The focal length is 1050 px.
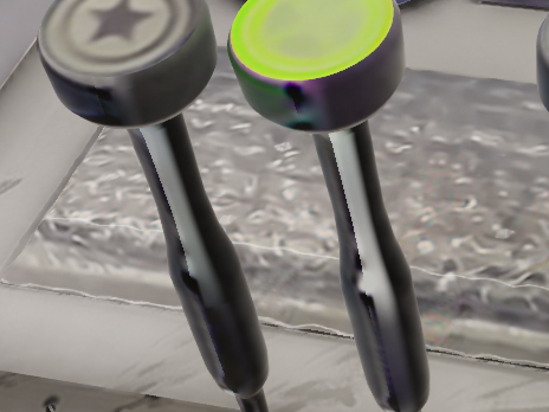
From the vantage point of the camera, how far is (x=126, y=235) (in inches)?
10.01

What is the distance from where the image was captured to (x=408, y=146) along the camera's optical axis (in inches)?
10.25

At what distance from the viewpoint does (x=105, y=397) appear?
0.22 metres

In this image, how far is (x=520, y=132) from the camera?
10.24 inches

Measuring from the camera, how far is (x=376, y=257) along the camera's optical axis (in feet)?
0.47

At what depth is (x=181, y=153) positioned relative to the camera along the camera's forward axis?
0.13 meters

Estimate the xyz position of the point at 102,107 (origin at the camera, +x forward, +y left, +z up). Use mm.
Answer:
(117, 19, 11)

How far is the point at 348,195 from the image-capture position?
133mm

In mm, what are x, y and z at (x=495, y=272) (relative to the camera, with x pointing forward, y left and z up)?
(230, -49, -15)

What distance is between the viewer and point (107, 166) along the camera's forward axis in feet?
0.88
